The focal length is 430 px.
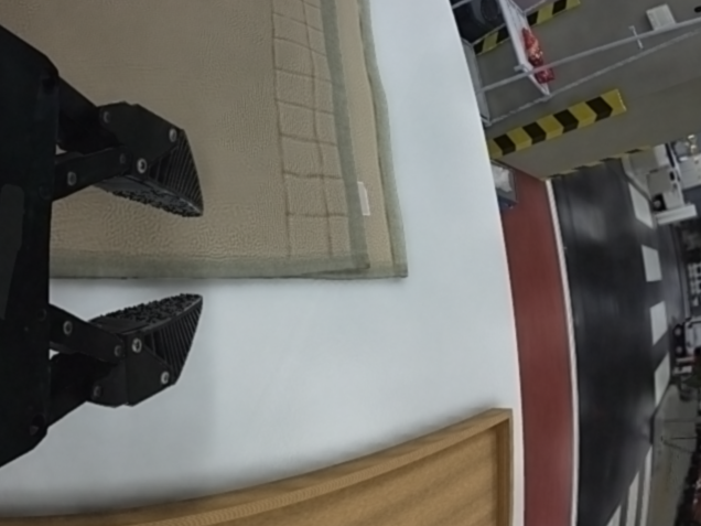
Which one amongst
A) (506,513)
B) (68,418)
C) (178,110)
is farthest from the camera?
(506,513)

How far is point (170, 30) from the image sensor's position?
0.243 metres

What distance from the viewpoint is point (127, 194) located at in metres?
0.150

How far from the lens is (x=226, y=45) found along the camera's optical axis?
0.272m

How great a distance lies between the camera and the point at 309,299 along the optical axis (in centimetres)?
29.6

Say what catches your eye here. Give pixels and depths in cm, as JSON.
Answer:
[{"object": "rack", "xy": [510, 27], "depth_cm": 165.6}, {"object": "wooden tray", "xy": [397, 457], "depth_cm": 29.3}]

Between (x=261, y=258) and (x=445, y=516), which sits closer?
(x=261, y=258)

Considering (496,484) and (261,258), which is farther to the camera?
(496,484)

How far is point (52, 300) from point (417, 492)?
1.009 feet

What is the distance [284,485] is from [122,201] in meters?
0.198

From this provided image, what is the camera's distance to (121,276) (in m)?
0.209

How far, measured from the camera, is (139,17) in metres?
0.229

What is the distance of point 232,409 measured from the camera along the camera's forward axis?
0.801 feet

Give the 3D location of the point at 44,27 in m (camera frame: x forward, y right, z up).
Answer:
(0.185, -0.189, 0.144)

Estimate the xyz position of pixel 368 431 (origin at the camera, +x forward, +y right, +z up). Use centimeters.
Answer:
(31.0, 1.4, -13.0)

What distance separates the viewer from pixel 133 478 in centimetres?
19.6

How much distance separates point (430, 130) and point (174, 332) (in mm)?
355

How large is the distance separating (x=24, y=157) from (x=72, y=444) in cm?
18.7
